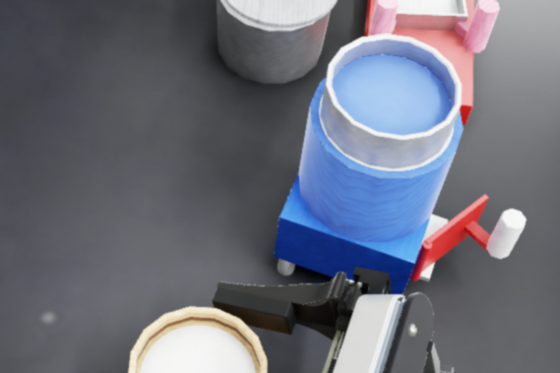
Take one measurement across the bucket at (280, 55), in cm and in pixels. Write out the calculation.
Actual size ≈ 7.7 cm
Endpoints: (217, 39), (321, 49)
Size in pixels = √((321 − 217)² + (49 − 39)²) = 104 px
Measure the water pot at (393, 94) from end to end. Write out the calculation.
Actual size ≈ 7.1 cm
Endpoints: (323, 90), (458, 112)
Size in pixels = √((458 − 323)² + (112 − 90)²) = 137 px
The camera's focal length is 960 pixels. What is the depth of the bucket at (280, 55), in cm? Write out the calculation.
Distance from the camera = focal length × actual size / size in pixels = 960 × 7.7 / 104 = 71.1 cm
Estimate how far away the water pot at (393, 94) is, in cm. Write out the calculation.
Distance from the camera = focal length × actual size / size in pixels = 960 × 7.1 / 137 = 49.8 cm
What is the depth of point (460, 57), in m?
0.705
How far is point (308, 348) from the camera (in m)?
0.597
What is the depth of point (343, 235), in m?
0.564
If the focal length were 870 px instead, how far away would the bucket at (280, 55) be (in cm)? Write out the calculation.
Distance from the camera = focal length × actual size / size in pixels = 870 × 7.7 / 104 = 64.4 cm
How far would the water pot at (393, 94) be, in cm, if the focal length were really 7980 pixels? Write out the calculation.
Distance from the camera = focal length × actual size / size in pixels = 7980 × 7.1 / 137 = 413.6 cm
